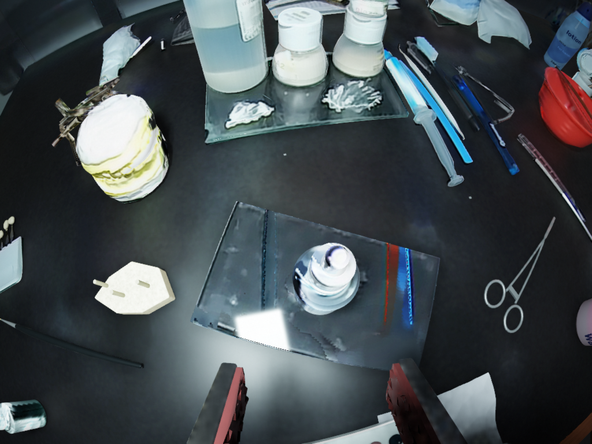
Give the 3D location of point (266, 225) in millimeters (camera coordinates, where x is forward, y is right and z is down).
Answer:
(185, -19, 2)

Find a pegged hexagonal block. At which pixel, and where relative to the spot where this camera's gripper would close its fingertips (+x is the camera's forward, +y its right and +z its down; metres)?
(134,287), offset (0.082, -0.116, -0.011)

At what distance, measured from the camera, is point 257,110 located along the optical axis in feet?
0.742

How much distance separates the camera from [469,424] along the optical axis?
0.139 m

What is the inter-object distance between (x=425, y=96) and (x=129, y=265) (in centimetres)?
29.5

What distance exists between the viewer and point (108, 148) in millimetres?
158

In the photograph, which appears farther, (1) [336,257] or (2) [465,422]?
(2) [465,422]

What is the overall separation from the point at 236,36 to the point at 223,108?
2.65 inches

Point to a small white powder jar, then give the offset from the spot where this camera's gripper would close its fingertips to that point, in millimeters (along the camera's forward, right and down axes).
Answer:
(347, 61), offset (144, 40, -202)

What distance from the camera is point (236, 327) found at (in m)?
0.161

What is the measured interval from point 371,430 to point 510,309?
5.37 inches

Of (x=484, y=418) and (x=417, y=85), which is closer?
(x=484, y=418)

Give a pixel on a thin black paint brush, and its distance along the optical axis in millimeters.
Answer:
[74, 348], 154 millimeters

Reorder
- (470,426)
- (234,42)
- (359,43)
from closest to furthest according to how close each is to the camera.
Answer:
(470,426) < (234,42) < (359,43)

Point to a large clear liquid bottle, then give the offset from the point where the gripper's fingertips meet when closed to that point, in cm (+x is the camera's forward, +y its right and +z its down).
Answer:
(240,28), offset (9.0, -4.9, -20.0)

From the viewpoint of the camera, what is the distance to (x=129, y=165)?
0.566ft

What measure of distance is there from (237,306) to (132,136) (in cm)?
13.2

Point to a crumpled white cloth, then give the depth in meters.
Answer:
(504, 21), 0.272 meters

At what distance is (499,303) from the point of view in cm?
17.1

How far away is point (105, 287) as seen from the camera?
0.167 meters

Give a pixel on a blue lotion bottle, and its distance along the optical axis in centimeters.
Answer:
(558,54), 27.3 centimeters

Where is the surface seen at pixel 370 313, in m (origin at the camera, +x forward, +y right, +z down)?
(0.164, 0.045, 0.056)

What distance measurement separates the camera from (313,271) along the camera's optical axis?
10.6 centimetres
